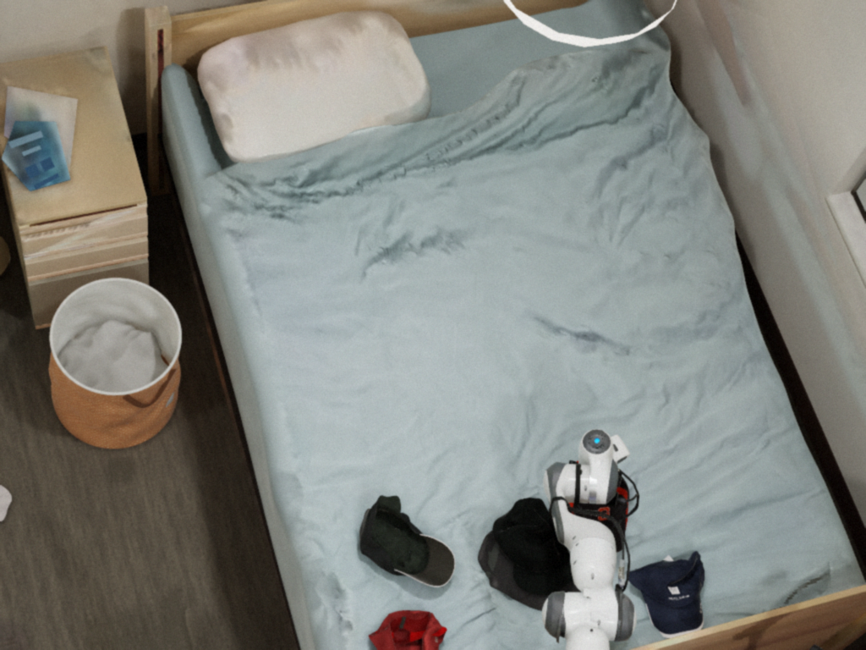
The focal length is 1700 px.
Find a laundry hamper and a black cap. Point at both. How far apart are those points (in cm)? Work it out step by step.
Laundry hamper: pixel (137, 346), depth ≈ 527.6 cm
Black cap: pixel (392, 536), depth ≈ 447.6 cm
Difference in the image plane ≈ 94.9 cm
Depth difference = 527.6 - 447.6 = 80.0 cm
Distance = √(difference in the image plane² + depth difference²) = √(94.9² + 80.0²) = 124.1 cm
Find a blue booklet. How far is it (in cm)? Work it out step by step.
Location: (44, 162)
Edges: (2, 161), (62, 146)
Size in pixels = √((62 - 2)² + (161 - 146)²) = 62 px
Physical size ≈ 17.6 cm
Depth = focal length × physical size / size in pixels = 1700 × 17.6 / 62 = 482.6 cm
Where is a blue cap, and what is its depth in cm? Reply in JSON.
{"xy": [665, 605], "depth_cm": 444.3}
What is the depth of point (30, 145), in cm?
493.1
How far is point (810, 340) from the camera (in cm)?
554.4
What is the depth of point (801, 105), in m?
5.254
